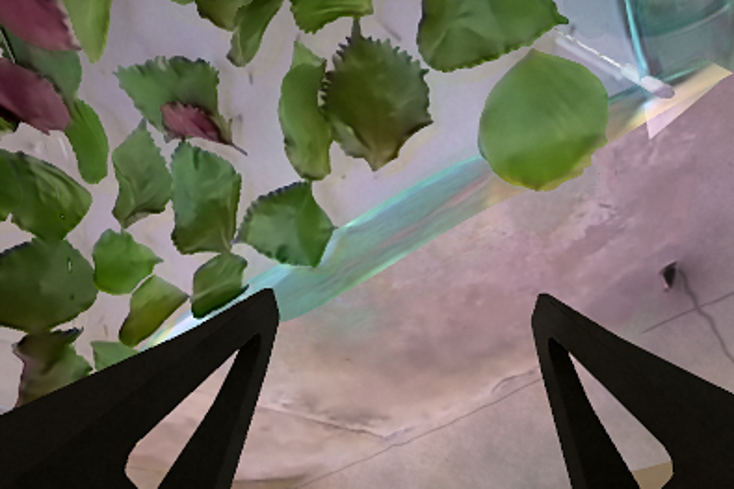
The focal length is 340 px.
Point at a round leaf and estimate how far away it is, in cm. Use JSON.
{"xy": [532, 112], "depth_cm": 17.5}
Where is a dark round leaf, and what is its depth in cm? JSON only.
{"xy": [32, 276], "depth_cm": 28.1}
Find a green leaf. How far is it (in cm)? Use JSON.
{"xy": [313, 158], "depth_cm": 21.0}
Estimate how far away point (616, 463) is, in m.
0.089
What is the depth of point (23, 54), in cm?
26.3
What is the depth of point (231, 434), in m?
0.090
